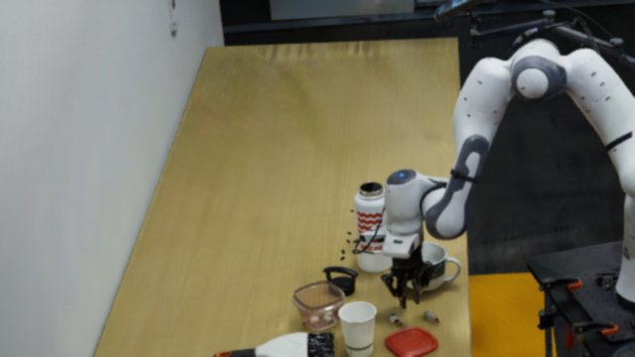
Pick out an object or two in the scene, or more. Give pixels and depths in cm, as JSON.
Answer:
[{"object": "food container", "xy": [315, 296], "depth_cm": 351.7}, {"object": "black lid", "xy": [343, 282], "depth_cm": 360.6}, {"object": "white paper cup", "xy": [354, 327], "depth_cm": 329.0}]

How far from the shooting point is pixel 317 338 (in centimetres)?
339.1

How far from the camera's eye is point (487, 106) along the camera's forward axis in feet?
10.413

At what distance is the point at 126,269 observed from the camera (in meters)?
3.786

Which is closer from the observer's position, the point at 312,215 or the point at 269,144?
the point at 312,215

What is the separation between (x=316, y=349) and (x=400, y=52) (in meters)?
1.881

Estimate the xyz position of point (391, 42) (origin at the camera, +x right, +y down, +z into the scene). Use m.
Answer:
(0.265, -0.488, 5.094)

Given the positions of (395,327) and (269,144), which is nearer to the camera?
(395,327)

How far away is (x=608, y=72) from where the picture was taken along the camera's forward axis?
3114 mm

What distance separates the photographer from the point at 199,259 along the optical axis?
3.806m

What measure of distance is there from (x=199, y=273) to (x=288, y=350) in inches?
19.34

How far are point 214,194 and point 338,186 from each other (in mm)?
361

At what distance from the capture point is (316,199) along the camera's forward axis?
4062 mm

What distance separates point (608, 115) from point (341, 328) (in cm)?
84.0

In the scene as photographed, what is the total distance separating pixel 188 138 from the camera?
4.491 m

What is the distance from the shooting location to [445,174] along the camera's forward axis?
4.148m

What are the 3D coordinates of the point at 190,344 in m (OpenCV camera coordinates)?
(-0.306, 0.402, 3.442)

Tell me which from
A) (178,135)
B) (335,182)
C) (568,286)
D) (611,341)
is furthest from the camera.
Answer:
(178,135)
